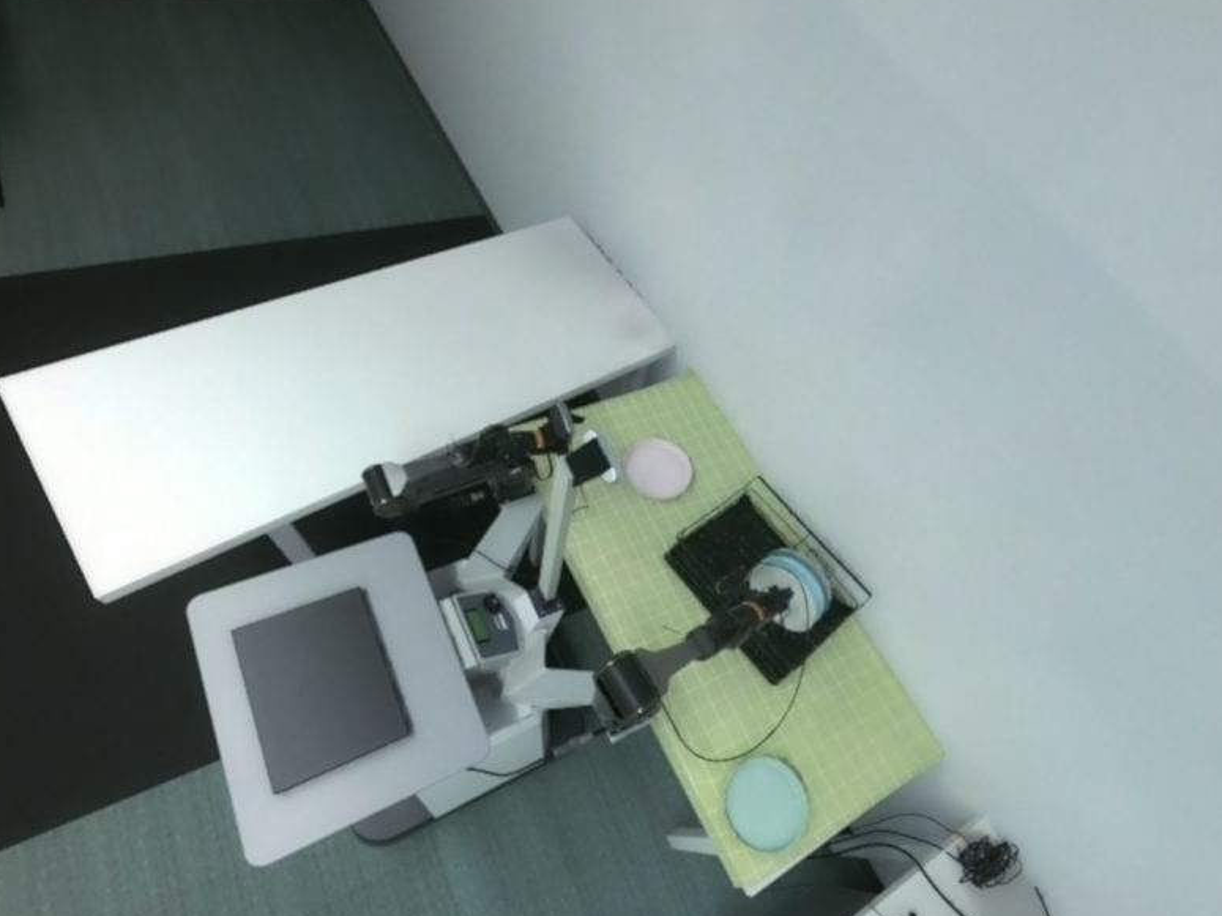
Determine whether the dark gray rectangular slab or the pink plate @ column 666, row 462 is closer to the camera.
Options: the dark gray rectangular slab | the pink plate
the dark gray rectangular slab
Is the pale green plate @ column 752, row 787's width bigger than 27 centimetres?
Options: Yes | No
No
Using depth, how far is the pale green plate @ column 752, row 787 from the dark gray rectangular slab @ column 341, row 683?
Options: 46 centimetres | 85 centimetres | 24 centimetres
85 centimetres
